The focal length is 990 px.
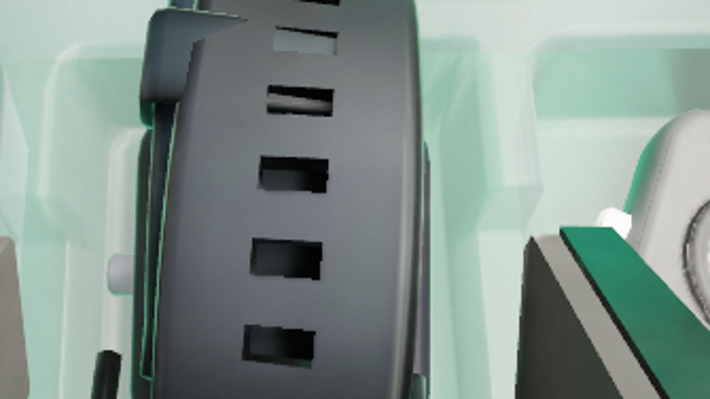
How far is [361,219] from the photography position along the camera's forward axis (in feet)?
0.243

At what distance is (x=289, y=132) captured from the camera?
0.077m

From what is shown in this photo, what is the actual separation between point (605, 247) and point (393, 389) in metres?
0.019

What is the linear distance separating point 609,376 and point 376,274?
0.073 feet

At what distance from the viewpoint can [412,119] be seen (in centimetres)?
7.8

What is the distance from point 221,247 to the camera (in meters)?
0.074

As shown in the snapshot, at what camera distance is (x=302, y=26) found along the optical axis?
83mm

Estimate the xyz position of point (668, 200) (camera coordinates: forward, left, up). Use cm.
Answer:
(12.6, -3.9, 0.0)

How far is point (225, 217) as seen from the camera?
0.075 metres

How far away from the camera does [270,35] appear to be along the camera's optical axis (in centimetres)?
8.2

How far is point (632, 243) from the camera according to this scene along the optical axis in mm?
124

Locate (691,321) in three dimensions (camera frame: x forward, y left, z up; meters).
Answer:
(0.062, -0.021, -0.008)

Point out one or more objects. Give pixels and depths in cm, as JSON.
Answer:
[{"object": "buckled watch", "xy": [310, 310], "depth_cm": 7.3}]

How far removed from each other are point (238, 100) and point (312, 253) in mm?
14
